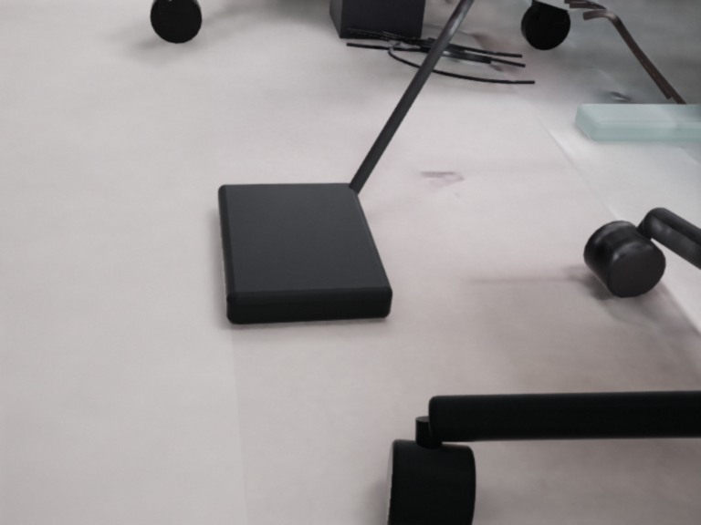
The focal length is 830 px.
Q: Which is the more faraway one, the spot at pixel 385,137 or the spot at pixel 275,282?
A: The spot at pixel 385,137
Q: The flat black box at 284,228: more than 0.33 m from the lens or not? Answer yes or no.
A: Yes
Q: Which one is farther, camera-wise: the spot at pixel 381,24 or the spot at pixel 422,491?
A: The spot at pixel 381,24
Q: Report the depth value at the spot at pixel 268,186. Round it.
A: 0.88 m
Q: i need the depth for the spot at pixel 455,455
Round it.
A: 0.54 m
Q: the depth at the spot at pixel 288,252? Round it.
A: 0.77 m
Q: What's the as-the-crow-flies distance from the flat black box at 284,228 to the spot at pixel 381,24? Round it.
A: 0.70 m
